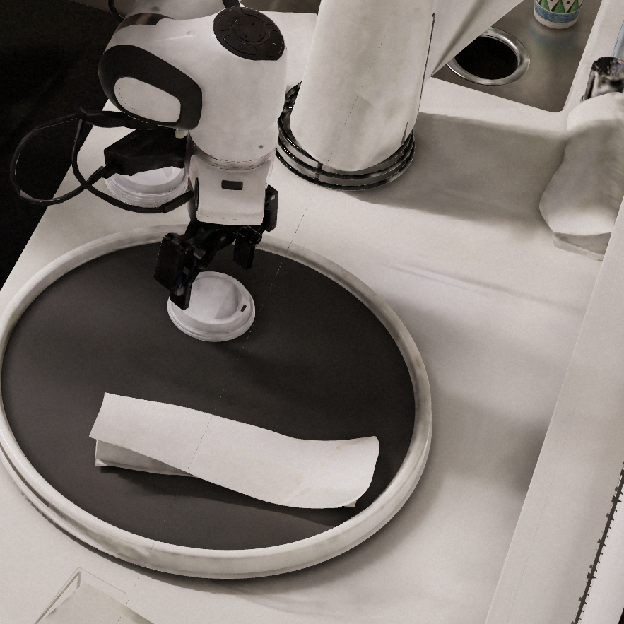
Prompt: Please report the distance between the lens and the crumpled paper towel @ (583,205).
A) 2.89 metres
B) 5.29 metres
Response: A

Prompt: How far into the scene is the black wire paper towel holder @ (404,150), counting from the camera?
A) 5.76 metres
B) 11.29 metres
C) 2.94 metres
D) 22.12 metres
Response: C

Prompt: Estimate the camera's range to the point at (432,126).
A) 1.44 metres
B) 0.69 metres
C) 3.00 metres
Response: C

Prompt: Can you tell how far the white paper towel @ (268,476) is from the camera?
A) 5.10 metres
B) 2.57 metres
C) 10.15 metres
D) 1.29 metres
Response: B

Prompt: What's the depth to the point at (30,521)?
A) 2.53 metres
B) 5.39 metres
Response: A

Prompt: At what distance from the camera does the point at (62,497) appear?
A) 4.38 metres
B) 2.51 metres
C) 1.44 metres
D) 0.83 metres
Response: B

